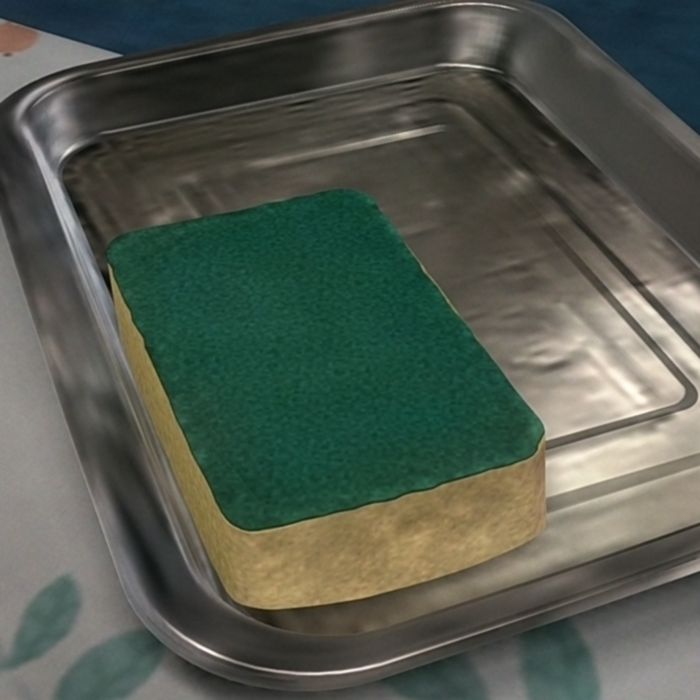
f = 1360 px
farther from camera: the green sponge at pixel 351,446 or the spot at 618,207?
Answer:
the spot at 618,207
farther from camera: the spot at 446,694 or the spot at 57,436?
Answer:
the spot at 57,436
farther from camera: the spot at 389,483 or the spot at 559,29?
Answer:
the spot at 559,29
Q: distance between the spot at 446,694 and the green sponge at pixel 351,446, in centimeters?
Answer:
5.1 cm
